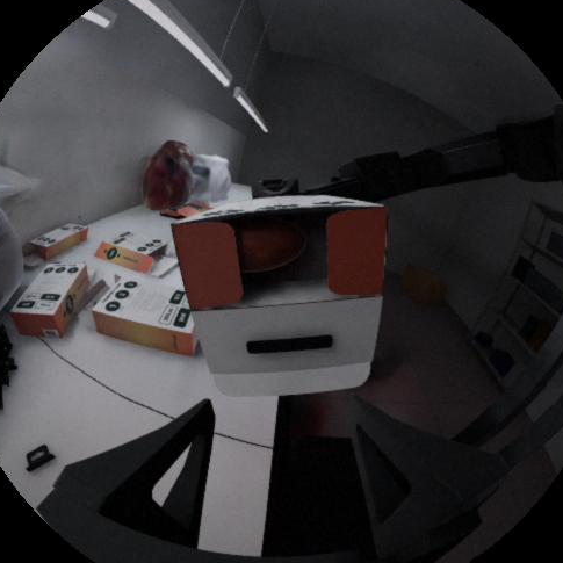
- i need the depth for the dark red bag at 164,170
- 920 mm
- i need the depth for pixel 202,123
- 1412 mm
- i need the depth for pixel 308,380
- 150 mm
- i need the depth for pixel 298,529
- 390 mm
